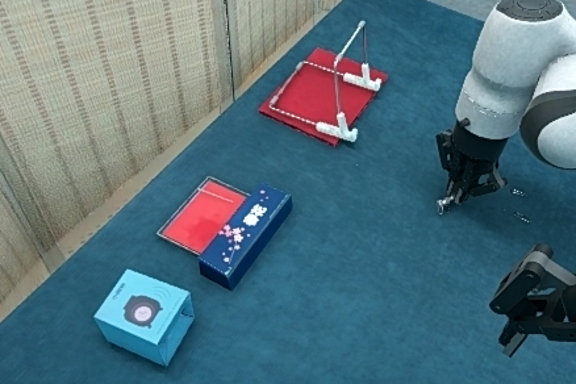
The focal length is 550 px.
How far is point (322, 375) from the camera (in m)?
0.688
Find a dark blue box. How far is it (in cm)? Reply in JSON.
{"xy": [250, 232], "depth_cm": 77.7}
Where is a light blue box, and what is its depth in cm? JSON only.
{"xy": [155, 332], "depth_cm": 63.3}
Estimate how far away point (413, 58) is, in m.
1.151
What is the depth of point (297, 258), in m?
0.798
